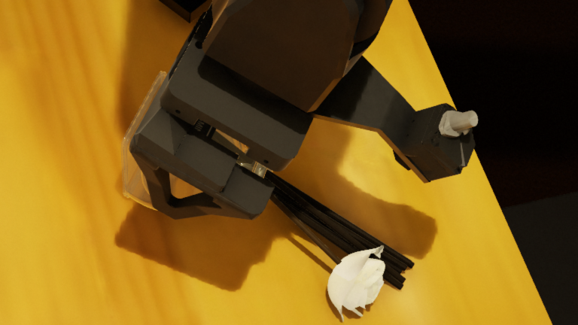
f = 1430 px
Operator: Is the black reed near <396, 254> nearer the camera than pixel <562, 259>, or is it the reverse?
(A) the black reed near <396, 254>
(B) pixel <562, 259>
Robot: A
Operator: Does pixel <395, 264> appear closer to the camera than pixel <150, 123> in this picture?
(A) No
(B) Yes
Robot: A
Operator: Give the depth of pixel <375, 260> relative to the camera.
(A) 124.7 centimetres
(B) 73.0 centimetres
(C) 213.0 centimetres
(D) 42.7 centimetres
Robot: B
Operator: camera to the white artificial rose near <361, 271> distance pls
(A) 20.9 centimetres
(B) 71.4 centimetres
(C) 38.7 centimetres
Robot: B
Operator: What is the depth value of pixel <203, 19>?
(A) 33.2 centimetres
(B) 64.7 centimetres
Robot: B
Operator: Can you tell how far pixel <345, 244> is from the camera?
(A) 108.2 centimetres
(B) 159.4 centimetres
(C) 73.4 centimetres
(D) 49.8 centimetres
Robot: C
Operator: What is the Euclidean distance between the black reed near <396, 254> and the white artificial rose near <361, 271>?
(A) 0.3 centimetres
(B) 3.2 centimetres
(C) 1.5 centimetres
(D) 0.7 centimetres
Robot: B
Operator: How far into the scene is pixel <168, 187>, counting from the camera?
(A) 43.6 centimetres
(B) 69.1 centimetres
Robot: B
